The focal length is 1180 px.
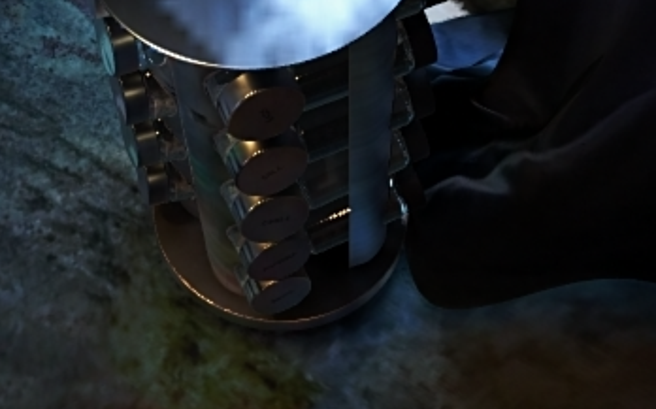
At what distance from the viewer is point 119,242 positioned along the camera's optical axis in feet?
3.00

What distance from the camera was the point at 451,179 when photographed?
2.833 ft

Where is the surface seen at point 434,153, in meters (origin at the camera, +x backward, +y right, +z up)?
(-0.894, 0.081, 0.039)

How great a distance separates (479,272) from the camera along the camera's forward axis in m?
0.86

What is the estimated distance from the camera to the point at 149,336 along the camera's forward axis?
879 millimetres

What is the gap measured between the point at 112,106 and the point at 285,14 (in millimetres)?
406

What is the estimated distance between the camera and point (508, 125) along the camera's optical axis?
2.781ft

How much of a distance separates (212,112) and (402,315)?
0.966 ft

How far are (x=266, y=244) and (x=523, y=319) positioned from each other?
23.5 cm

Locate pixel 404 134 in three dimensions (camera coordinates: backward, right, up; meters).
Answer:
(-0.794, 0.051, 0.047)

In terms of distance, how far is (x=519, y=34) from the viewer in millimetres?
742

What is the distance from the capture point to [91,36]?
3.305ft

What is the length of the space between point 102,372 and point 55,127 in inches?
8.54

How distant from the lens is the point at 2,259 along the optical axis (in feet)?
2.98

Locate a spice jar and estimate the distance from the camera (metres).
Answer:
(244, 95), 0.606 metres
